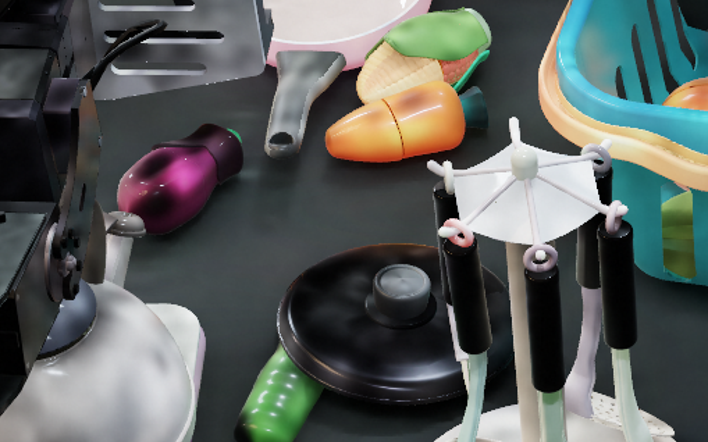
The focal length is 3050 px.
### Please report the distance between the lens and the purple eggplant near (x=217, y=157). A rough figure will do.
1.5 m

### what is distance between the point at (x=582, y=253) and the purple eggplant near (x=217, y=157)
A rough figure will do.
0.3 m

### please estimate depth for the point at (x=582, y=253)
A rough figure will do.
1.2 m

